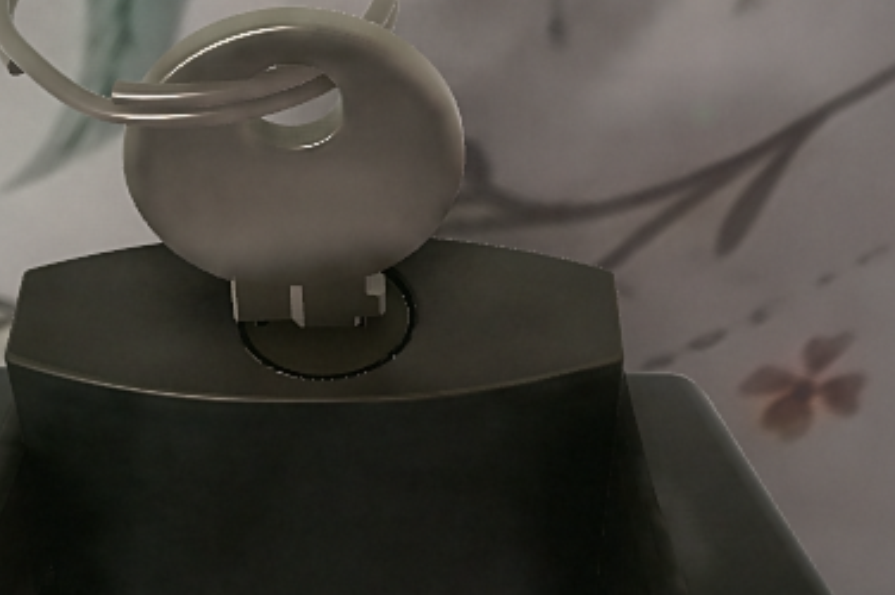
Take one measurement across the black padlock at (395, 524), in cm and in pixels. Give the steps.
True span: about 3.2 cm
Edge pixels: (45, 524), (604, 524)
Apparent span = 604 - 45 = 559 px
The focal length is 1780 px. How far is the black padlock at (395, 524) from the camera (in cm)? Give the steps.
Depth = focal length * true span / apparent span = 1780 * 3.2 / 559 = 10.2 cm
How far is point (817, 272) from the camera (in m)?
0.138
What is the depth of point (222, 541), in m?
0.098
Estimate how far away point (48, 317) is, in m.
0.094
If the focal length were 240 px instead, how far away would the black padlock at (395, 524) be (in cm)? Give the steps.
Depth = focal length * true span / apparent span = 240 * 3.2 / 559 = 1.4 cm
